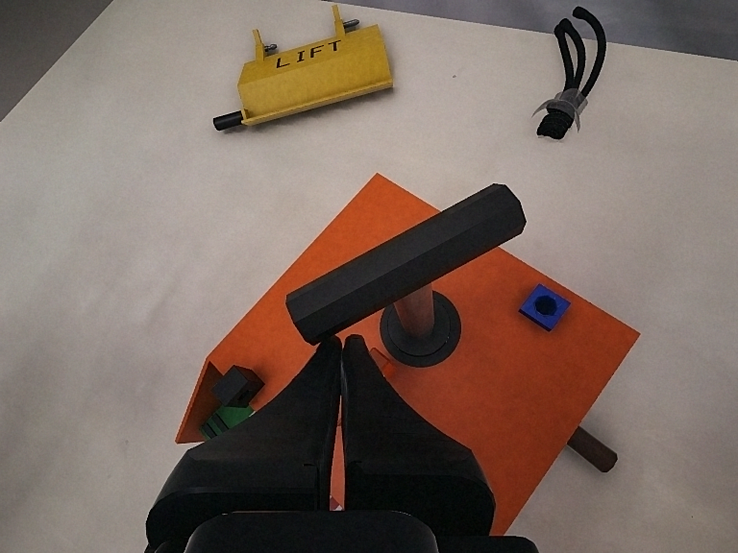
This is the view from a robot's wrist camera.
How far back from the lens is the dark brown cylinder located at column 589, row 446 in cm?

Looks like 22.5 cm.

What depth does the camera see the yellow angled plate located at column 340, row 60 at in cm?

Depth: 39.1 cm.

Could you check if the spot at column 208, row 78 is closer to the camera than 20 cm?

no

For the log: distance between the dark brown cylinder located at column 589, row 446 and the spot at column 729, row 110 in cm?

Just about 31.9 cm.

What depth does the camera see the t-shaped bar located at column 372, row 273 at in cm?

It's 10.8 cm away.

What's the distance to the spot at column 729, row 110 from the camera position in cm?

Looks like 31.8 cm.

